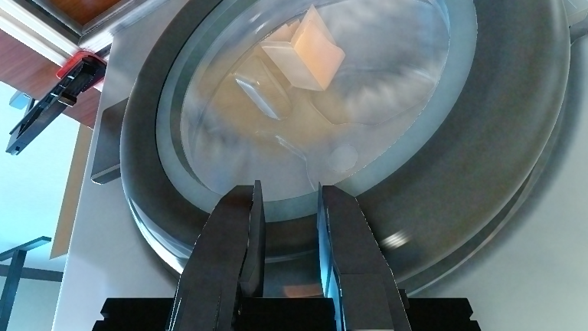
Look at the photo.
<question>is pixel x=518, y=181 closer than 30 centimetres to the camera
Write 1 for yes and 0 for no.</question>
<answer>1</answer>
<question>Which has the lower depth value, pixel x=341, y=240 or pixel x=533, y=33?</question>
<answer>Pixel x=341, y=240 is nearer.</answer>
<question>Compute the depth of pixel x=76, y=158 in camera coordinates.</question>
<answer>Maybe 64.7 centimetres.</answer>
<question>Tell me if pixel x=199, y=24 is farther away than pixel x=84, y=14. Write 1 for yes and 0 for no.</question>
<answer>0</answer>
